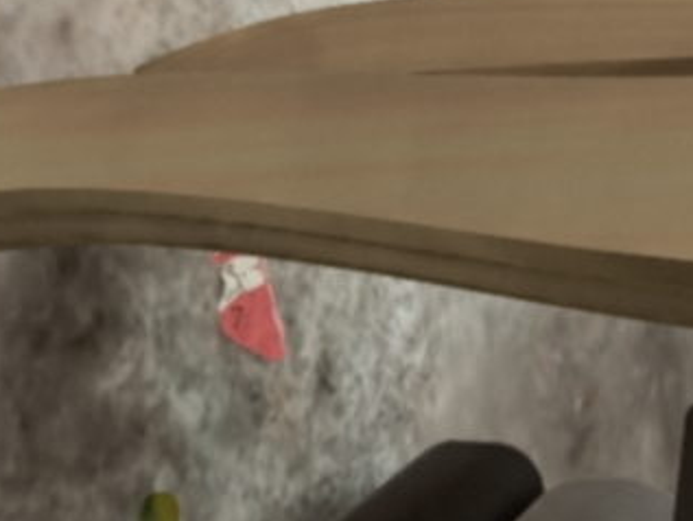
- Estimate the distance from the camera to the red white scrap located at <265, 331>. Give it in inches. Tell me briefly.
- 26 inches.
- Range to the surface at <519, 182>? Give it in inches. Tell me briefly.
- 12 inches.
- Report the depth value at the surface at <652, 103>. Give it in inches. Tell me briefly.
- 11 inches or so.
